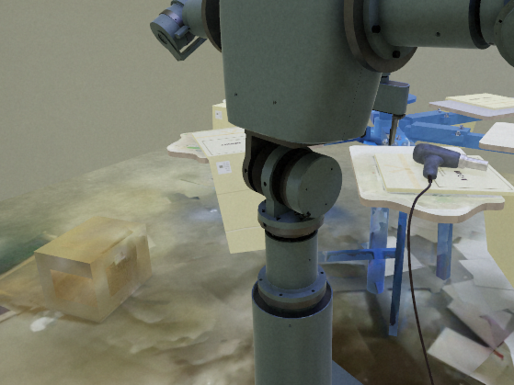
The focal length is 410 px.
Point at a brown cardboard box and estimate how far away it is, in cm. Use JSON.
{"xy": [87, 274], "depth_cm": 188.9}
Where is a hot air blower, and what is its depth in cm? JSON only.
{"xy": [435, 153], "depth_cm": 120.3}
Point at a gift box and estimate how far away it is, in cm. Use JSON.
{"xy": [511, 236], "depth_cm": 116.1}
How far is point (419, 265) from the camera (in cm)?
237.6
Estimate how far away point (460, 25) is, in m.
0.44
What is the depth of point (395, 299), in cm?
181.6
